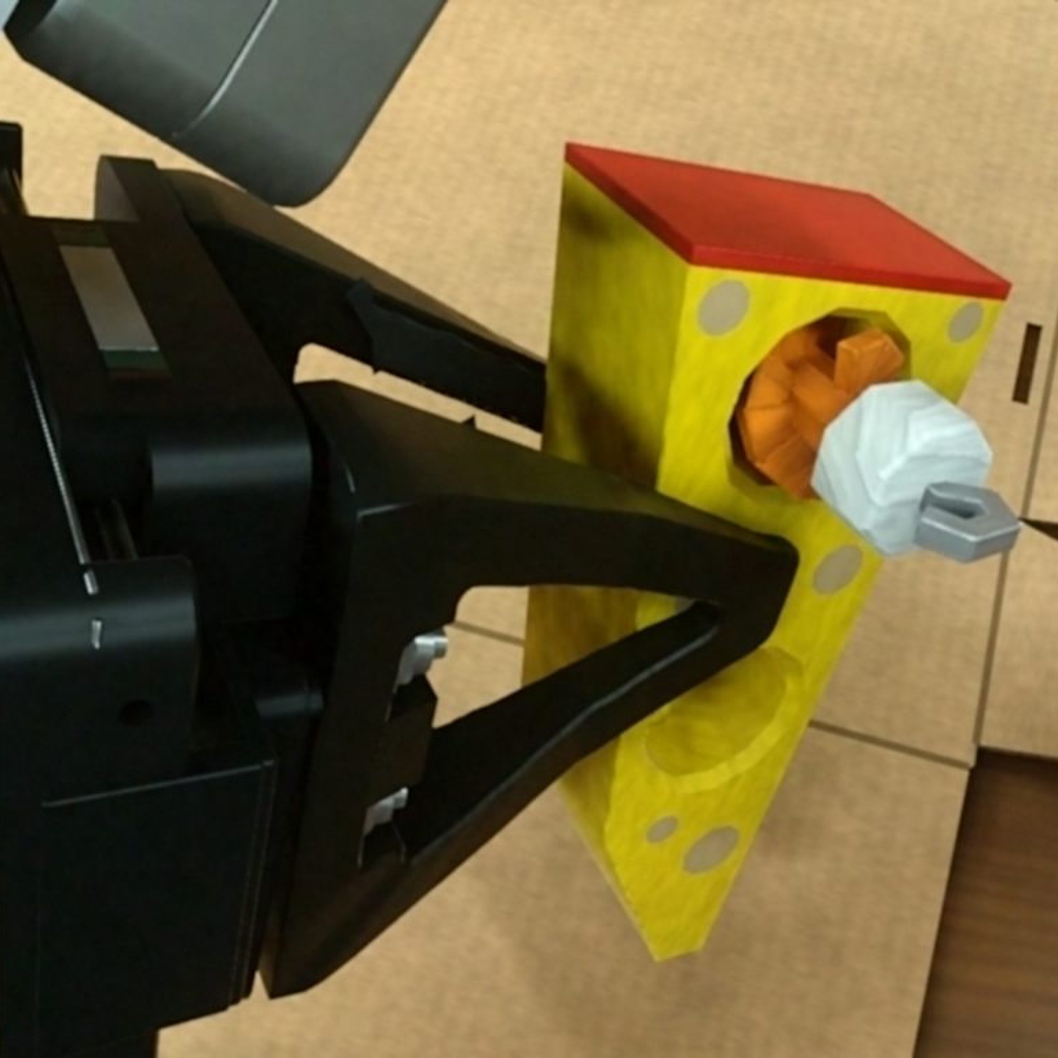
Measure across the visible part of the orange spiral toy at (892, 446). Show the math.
Actual size ~ 1.9 cm
Edge pixels: (833, 513), (939, 395)
Size in the image = sqrt((939 - 833)**2 + (513 - 395)**2) = 159 px
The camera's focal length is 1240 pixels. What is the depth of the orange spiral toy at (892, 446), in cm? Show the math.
Depth = focal length * actual size / size in the image = 1240 * 1.9 / 159 = 14.8 cm
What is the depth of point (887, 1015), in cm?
26.2
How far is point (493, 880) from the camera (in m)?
0.27
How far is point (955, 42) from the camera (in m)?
0.37
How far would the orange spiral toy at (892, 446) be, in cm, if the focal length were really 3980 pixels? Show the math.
Depth = focal length * actual size / size in the image = 3980 * 1.9 / 159 = 47.6 cm
